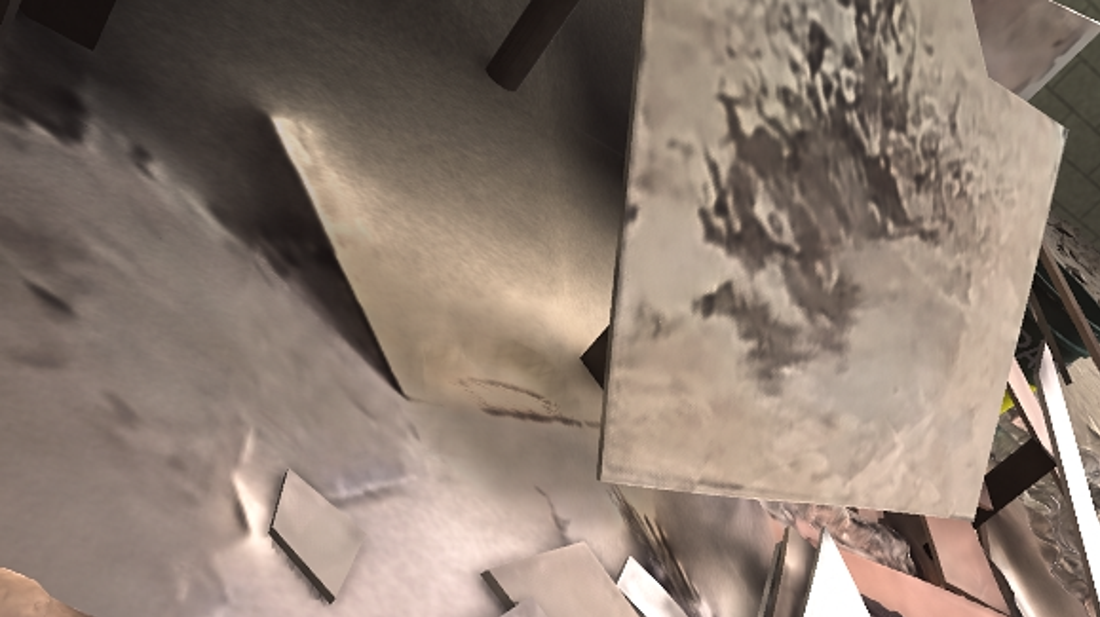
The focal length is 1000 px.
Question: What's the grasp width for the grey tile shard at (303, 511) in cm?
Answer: 6.9 cm

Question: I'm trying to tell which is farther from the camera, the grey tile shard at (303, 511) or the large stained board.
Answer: the large stained board

